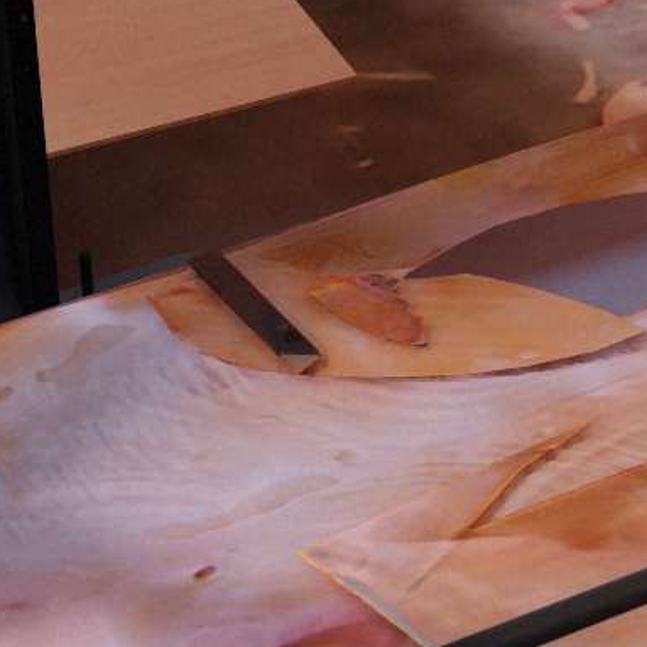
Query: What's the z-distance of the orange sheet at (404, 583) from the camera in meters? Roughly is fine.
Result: 1.3 metres.
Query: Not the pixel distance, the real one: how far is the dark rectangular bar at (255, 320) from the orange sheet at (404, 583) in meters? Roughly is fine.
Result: 0.3 metres.
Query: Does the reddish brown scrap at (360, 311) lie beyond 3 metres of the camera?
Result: No.
